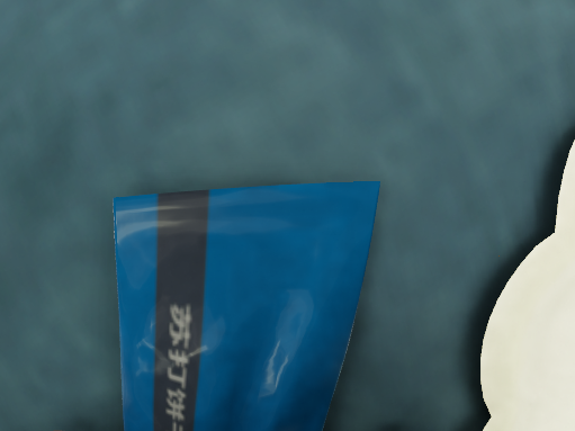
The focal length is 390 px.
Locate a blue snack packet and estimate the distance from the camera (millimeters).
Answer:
(206,288), 74 millimeters

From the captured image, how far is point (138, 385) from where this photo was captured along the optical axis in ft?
0.233

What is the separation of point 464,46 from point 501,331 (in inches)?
2.75

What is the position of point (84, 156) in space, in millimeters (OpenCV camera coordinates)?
(-46, -14, 81)

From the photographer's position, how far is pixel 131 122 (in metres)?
0.082

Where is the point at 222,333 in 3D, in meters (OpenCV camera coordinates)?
(-0.012, 0.023, 0.072)

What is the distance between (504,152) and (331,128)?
46 millimetres

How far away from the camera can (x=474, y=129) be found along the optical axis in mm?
89

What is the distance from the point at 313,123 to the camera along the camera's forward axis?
8.5 cm

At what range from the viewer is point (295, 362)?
7.5 cm

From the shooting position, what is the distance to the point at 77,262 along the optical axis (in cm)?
8.2

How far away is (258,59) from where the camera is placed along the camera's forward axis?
84 mm

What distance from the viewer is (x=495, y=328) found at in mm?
81

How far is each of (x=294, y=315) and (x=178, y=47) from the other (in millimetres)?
65

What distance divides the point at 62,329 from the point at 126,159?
0.148ft
